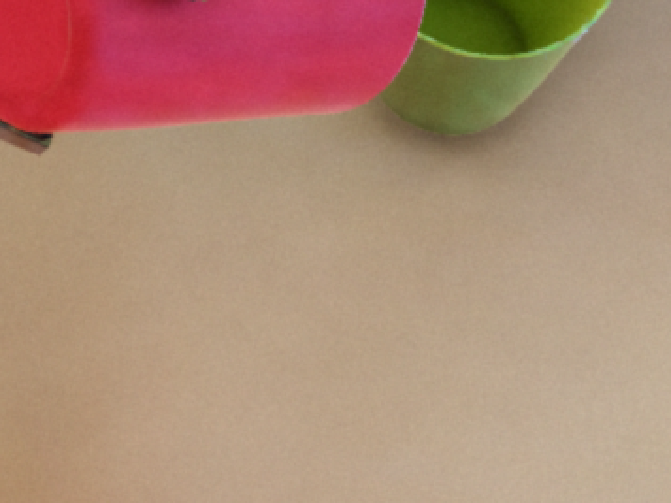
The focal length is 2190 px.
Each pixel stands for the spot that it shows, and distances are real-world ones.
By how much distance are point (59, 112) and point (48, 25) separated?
0.018m

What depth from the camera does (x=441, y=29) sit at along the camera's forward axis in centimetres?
69.4

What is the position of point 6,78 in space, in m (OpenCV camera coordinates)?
(-0.068, -0.036, 0.449)

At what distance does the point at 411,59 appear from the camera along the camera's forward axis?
24.51 inches

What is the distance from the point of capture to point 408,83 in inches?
25.34

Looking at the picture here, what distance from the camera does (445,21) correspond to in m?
0.695

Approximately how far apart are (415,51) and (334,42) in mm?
150

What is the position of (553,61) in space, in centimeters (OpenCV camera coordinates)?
(6.2, -5.4, 62.5)

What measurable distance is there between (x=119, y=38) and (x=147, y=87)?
0.015 m

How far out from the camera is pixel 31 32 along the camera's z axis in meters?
0.440

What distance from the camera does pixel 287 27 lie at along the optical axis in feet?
1.495

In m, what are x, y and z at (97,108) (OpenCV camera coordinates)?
(-0.048, -0.029, 0.440)

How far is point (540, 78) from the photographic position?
2.103 feet

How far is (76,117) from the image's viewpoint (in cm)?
44.1

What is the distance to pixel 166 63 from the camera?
1.445 ft
